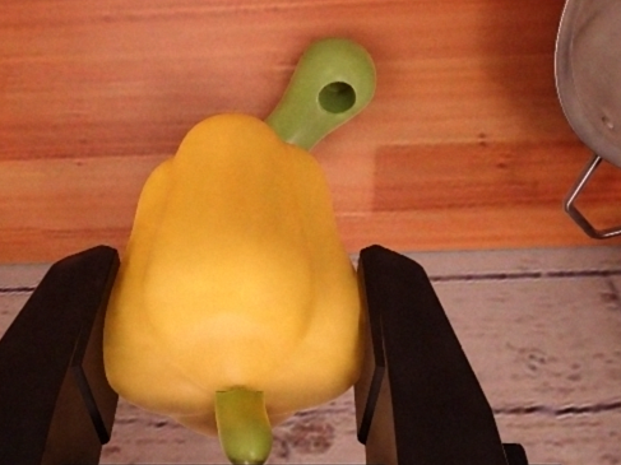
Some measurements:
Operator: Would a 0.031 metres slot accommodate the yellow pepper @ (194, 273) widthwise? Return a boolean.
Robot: false
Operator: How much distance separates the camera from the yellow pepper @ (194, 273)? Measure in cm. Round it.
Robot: approx. 10 centimetres
